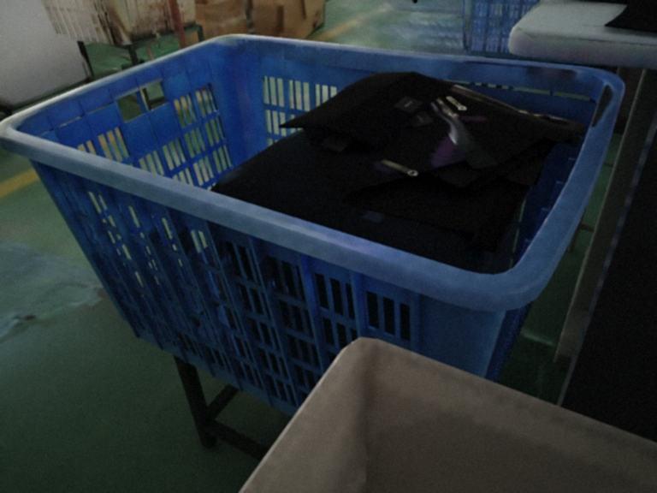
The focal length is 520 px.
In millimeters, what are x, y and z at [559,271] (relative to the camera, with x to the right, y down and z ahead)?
(656, 72, 1476)

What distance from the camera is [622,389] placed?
754mm

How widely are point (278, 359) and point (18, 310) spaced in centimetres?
110.9

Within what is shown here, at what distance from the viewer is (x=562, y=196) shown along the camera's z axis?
478mm

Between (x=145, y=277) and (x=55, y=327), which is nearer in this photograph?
(x=145, y=277)

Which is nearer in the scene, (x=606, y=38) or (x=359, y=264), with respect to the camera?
(x=359, y=264)

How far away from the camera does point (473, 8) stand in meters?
1.96

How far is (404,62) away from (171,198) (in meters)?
0.47

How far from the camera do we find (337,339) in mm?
566

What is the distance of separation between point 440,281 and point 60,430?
1.05 meters

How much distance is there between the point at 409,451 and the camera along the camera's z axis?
1.340 ft

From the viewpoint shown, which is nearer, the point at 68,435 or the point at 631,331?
the point at 631,331

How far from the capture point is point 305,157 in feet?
2.23

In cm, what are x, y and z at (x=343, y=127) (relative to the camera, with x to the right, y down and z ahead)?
(1.7, -13.4, 59.0)

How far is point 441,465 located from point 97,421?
970 mm

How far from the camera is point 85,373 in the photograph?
49.13 inches

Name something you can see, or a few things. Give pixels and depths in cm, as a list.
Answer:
- blue basket (467, 331): 44.7 cm
- black metal stand (194, 389): 96.4 cm
- black bag (409, 92): 67.7 cm

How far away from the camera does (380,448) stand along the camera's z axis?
16.82 inches
